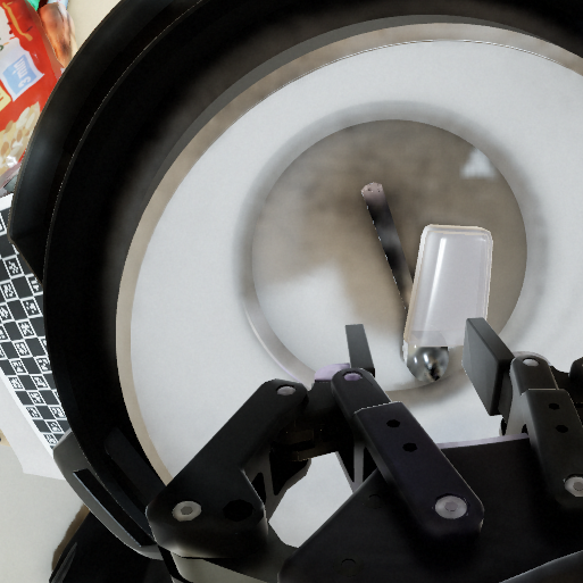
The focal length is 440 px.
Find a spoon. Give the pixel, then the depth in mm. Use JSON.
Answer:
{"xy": [380, 203], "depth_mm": 262}

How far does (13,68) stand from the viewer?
0.267 meters

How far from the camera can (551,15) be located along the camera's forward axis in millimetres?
103

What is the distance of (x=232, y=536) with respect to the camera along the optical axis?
69mm

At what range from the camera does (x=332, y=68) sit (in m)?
0.109

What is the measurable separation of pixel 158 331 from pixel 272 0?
119mm

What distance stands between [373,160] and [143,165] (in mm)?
165

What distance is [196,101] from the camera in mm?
124

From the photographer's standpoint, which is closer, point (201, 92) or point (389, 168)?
point (201, 92)

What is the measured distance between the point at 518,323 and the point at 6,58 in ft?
1.453

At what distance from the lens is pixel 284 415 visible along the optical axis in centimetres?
10.6

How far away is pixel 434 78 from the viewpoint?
0.156 meters

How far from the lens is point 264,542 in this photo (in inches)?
2.93

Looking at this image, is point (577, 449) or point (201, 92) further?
point (201, 92)

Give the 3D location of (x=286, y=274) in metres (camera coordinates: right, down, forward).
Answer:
(-0.003, -0.011, 0.286)

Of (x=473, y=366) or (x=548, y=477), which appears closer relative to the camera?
(x=548, y=477)

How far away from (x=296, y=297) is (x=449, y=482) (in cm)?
22.3

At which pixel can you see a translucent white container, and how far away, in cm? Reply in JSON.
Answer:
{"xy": [458, 297], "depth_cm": 25.5}

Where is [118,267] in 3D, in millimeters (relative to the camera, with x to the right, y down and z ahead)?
(-60, -8, 144)
